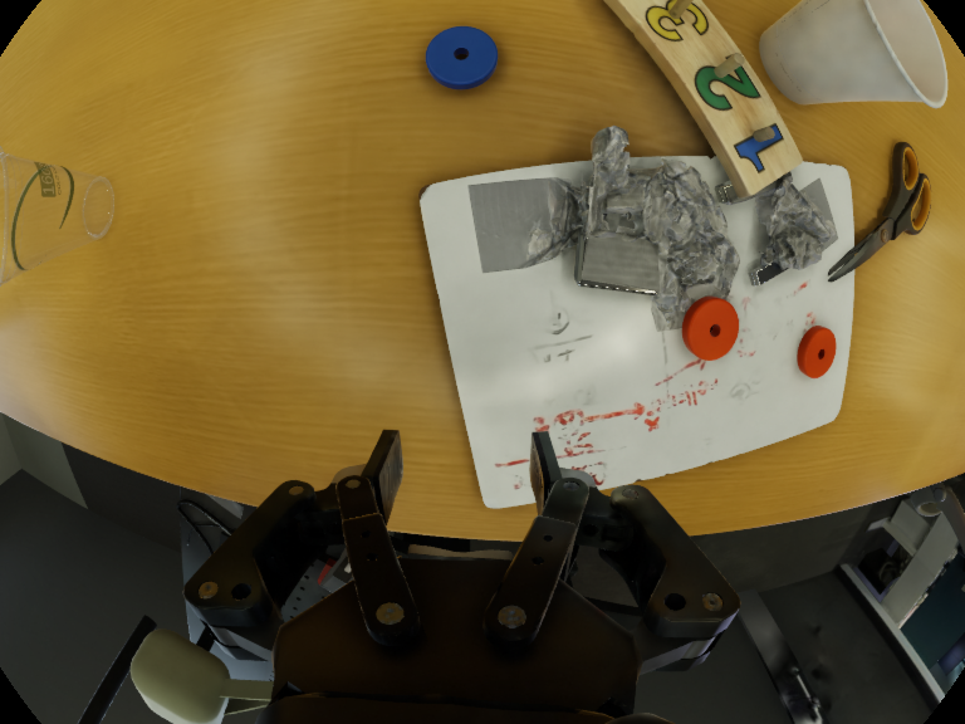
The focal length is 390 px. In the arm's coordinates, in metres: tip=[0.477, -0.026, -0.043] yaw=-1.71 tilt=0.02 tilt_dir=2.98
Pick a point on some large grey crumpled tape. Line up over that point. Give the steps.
Large grey crumpled tape: at (679, 200)
Spot straight below the gripper: (470, 397)
Error right in the image ≈ 0.108 m
Error up in the image ≈ 0.112 m
Image right, in the arm's axes = (cos(yaw), sin(yaw)) = (cos(-1.71), sin(-1.71)) = (-0.139, -0.990)
Image up, in the arm's axes = (-sin(yaw), cos(yaw)) = (0.990, -0.139)
Move = error right · image right + error up · image up = 0.108 · (-0.139, -0.990) + 0.112 · (0.990, -0.139) = (0.096, -0.122) m
Goal = tip + move = (0.477, -0.026) + (0.096, -0.122) = (0.573, -0.148) m
Distance to move = √(0.096² + (-0.122)²) = 0.155 m
Already lined up (within 0.02 m)? 0.155 ≥ 0.02, so no
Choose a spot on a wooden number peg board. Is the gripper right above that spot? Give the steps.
Wooden number peg board: at (763, 143)
Spot straight below the gripper: (470, 397)
Error right in the image ≈ 0.161 m
Error up in the image ≈ 0.153 m
Image right, in the arm's axes = (cos(yaw), sin(yaw)) = (cos(-1.71), sin(-1.71)) = (-0.139, -0.990)
Image up, in the arm's axes = (-sin(yaw), cos(yaw)) = (0.990, -0.139)
Move = error right · image right + error up · image up = 0.161 · (-0.139, -0.990) + 0.153 · (0.990, -0.139) = (0.129, -0.181) m
Goal = tip + move = (0.477, -0.026) + (0.129, -0.181) = (0.606, -0.207) m
Distance to move = √(0.129² + (-0.181)²) = 0.222 m
Lined up (within 0.02 m)? 0.222 ≥ 0.02, so no
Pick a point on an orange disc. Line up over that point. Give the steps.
Orange disc: at (701, 348)
Spot straight below the gripper: (470, 397)
Error right in the image ≈ 0.133 m
Error up in the image ≈ 0.032 m
Image right, in the arm's axes = (cos(yaw), sin(yaw)) = (cos(-1.71), sin(-1.71)) = (-0.139, -0.990)
Image up, in the arm's axes = (-sin(yaw), cos(yaw)) = (0.990, -0.139)
Move = error right · image right + error up · image up = 0.133 · (-0.139, -0.990) + 0.032 · (0.990, -0.139) = (0.013, -0.136) m
Goal = tip + move = (0.477, -0.026) + (0.013, -0.136) = (0.490, -0.162) m
Distance to move = √(0.013² + (-0.136)²) = 0.137 m
Already lined up (within 0.02 m)? 0.137 ≥ 0.02, so no
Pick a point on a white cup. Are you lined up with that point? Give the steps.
White cup: at (812, 74)
Spot straight below the gripper: (470, 397)
Error right in the image ≈ 0.197 m
Error up in the image ≈ 0.204 m
Image right, in the arm's axes = (cos(yaw), sin(yaw)) = (cos(-1.71), sin(-1.71)) = (-0.139, -0.990)
Image up, in the arm's axes = (-sin(yaw), cos(yaw)) = (0.990, -0.139)
Move = error right · image right + error up · image up = 0.197 · (-0.139, -0.990) + 0.204 · (0.990, -0.139) = (0.175, -0.223) m
Goal = tip + move = (0.477, -0.026) + (0.175, -0.223) = (0.652, -0.249) m
Distance to move = √(0.175² + (-0.223)²) = 0.283 m
Lined up (within 0.02 m)? 0.283 ≥ 0.02, so no
